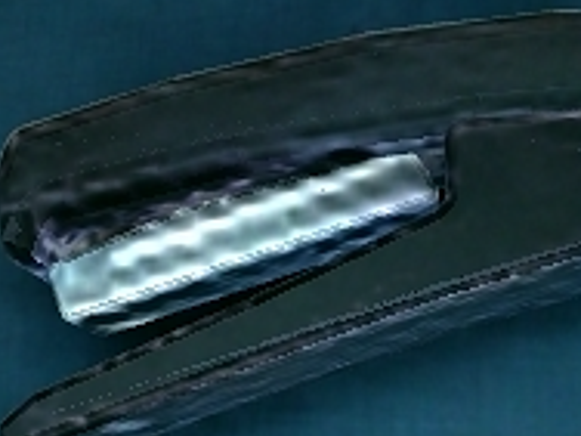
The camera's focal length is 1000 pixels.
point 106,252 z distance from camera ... 6 inches.
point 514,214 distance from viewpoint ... 6 inches.
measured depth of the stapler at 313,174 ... 6 inches.
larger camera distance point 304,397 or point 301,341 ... Point 304,397.
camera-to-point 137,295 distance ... 6 inches.
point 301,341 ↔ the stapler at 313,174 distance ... 1 inch.
